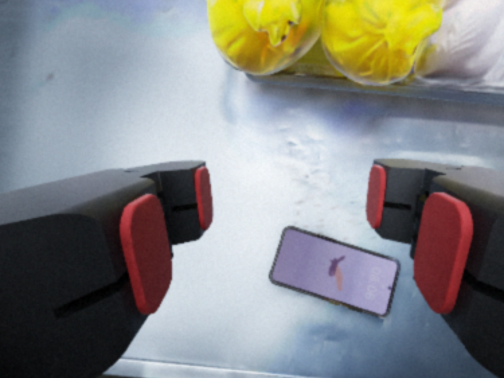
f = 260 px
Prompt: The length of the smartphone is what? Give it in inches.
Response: 6.5 in.

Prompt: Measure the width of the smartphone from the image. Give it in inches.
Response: 3.2 in.

